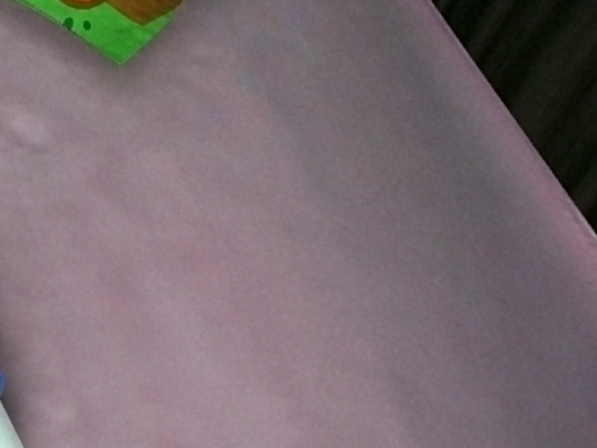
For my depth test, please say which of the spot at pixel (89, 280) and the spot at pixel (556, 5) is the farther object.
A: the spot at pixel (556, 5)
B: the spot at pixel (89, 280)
A: the spot at pixel (556, 5)
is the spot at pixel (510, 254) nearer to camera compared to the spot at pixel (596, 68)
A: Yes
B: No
A: Yes
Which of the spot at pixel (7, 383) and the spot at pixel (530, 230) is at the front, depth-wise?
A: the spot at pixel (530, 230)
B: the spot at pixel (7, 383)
B: the spot at pixel (7, 383)
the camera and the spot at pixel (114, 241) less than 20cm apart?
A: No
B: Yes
A: No
